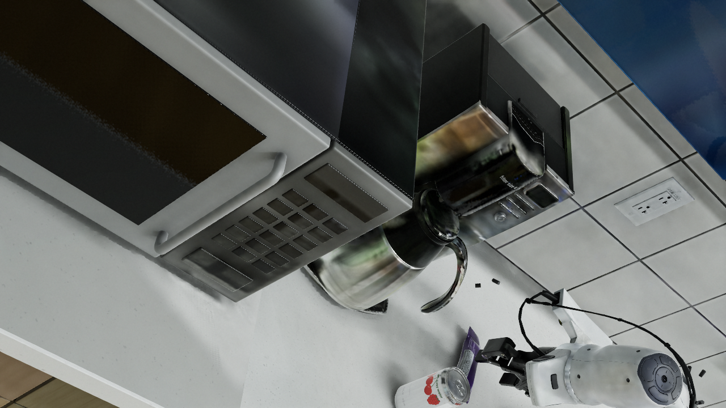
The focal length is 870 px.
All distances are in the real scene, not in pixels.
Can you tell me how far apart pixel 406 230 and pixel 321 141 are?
357 millimetres

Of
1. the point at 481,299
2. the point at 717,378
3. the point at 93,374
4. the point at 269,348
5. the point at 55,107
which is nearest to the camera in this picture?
the point at 55,107

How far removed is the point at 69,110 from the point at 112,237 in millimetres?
222

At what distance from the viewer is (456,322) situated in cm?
152.9

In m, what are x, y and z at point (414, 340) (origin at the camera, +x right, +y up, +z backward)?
(0.084, -0.222, -1.419)

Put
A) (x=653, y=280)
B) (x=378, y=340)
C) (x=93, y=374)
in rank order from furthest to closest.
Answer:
(x=653, y=280) → (x=378, y=340) → (x=93, y=374)

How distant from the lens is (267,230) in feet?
3.314

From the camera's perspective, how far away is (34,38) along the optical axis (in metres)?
0.817

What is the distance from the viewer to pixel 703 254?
1.694 m

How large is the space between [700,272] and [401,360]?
72.3 centimetres

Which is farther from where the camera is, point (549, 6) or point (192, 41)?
point (549, 6)

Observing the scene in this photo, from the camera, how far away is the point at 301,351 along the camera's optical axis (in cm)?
121.6

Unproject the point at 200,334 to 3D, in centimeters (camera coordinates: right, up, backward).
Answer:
(-20.4, -16.4, -109.6)

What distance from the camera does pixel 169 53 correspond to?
2.684ft

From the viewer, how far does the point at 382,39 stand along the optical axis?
1.070 meters

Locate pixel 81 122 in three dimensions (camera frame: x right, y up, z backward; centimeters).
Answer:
(-28.9, 8.3, -89.5)

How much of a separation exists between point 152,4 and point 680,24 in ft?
1.663

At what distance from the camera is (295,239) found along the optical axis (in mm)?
1018

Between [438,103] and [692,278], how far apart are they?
840mm

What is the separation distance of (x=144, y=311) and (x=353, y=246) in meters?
0.324

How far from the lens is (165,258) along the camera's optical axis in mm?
1070

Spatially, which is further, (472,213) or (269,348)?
(472,213)

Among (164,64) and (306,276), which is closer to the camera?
(164,64)
